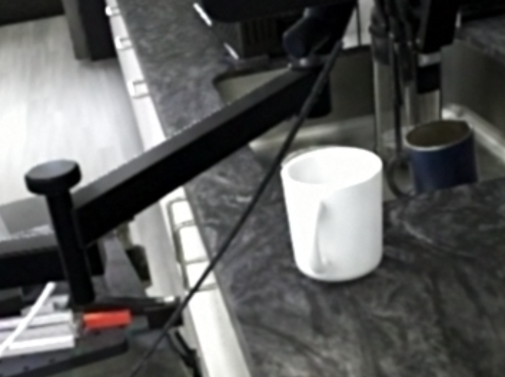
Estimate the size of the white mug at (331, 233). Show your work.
True size ≈ 11.6 cm
Edges: (331, 148), (331, 281)
Apparent size = 281 - 148 = 133 px
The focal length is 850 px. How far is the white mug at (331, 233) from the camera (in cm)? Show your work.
Distance from the camera = focal length · true size / apparent size = 850 · 11.6 / 133 = 74.1 cm
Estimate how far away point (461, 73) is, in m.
1.32
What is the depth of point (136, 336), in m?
0.85
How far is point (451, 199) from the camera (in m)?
0.81
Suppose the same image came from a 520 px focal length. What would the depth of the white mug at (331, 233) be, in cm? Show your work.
Distance from the camera = focal length · true size / apparent size = 520 · 11.6 / 133 = 45.4 cm
